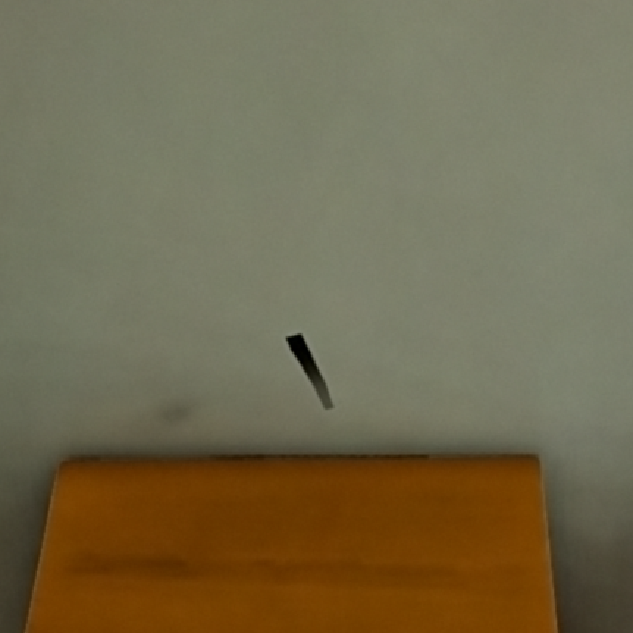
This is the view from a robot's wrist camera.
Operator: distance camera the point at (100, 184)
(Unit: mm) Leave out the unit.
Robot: 122
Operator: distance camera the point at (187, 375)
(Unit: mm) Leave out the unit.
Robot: 133
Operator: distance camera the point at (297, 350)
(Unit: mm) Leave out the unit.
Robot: 131
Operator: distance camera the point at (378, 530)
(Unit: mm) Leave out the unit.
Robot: 131
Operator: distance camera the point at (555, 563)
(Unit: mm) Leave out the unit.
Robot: 146
